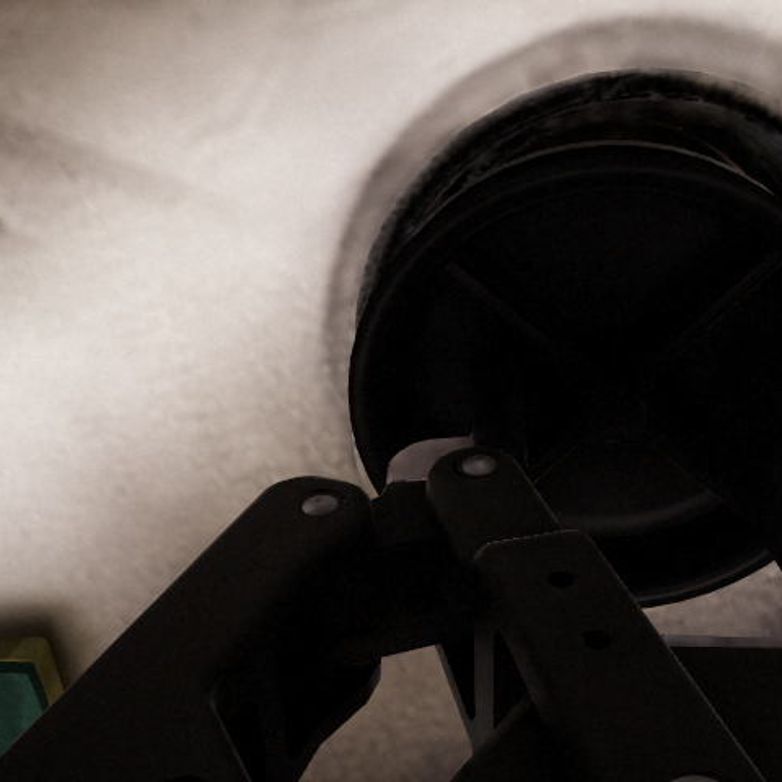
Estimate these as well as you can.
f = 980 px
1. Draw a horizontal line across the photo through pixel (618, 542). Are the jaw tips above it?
Yes.
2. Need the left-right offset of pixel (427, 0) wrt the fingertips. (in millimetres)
About 31 mm left, I think.
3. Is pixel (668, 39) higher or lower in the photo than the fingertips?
Pixel (668, 39) is higher in the photo.
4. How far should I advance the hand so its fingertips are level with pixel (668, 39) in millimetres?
Estimated 20 mm.
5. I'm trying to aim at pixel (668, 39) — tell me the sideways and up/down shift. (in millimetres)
Move 8 mm right and 56 mm up.
